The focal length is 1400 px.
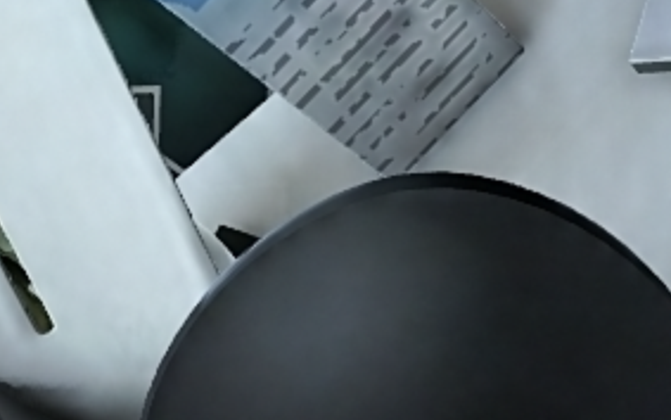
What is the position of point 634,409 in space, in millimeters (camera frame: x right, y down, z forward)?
(31, 21, 147)

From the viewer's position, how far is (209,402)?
0.470 ft

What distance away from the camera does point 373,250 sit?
0.127 meters

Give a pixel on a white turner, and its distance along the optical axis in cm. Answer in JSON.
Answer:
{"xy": [86, 238], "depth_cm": 25.6}

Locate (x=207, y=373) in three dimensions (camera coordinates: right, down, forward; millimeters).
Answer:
(-13, 16, 139)

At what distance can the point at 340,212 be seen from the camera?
0.120 metres

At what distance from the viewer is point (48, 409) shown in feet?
0.847

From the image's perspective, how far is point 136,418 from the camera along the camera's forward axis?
0.847ft

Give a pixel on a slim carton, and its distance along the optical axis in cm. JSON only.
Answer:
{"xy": [314, 24], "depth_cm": 44.6}

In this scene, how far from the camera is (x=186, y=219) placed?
25.5cm

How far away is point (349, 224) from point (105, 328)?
0.143 metres

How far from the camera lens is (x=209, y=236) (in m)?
0.439

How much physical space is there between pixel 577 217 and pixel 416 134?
0.369 metres

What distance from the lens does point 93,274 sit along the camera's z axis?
0.841ft
